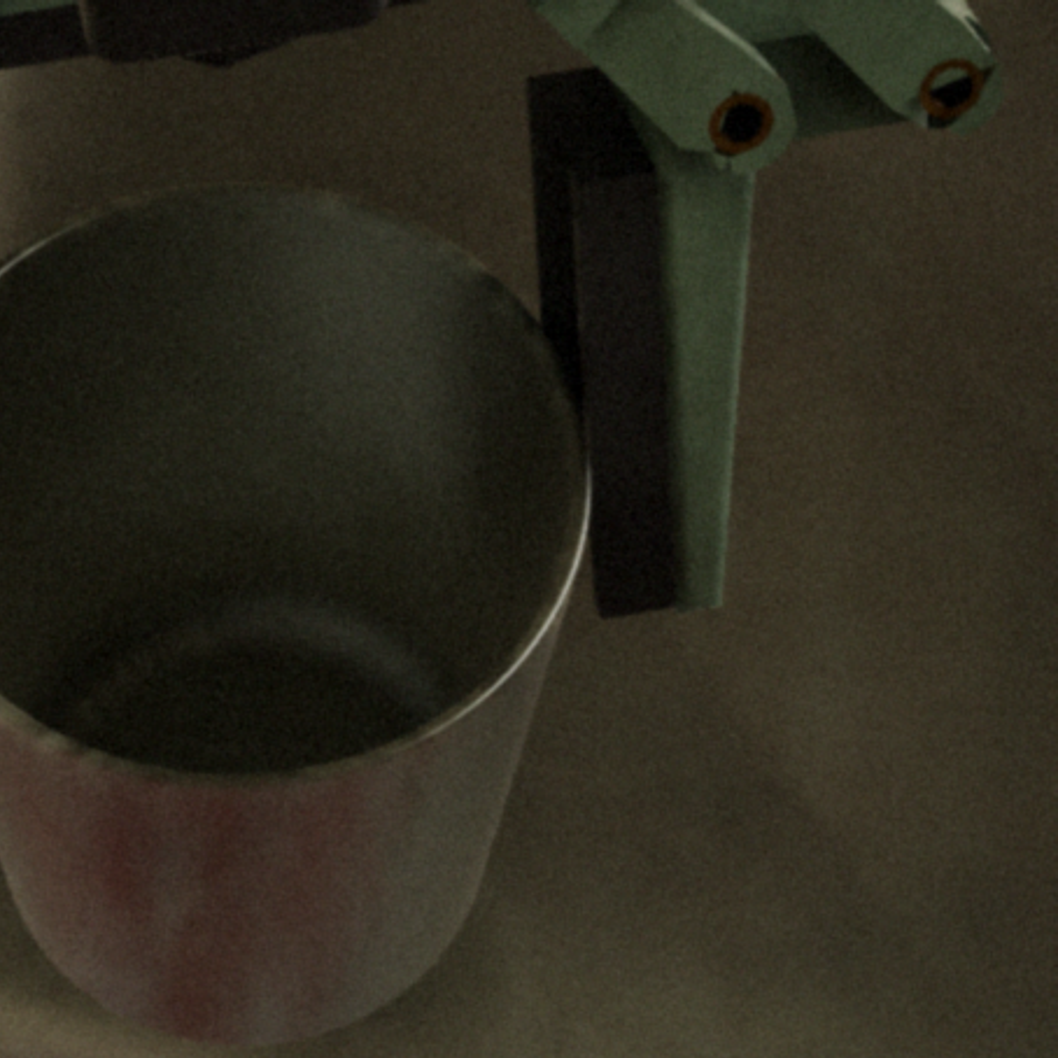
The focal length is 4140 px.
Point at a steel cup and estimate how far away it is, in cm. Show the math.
Pixel: (315, 422)
Endpoints: (80, 987), (328, 191)
Apparent size = sqrt((328 - 80)**2 + (987 - 191)**2) = 834 px
True size ~ 8.9 cm
Distance from the camera = focal length * true size / apparent size = 4140 * 8.9 / 834 = 44.2 cm
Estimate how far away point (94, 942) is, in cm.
42.9
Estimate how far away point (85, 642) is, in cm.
46.3
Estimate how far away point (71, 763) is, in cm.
38.2
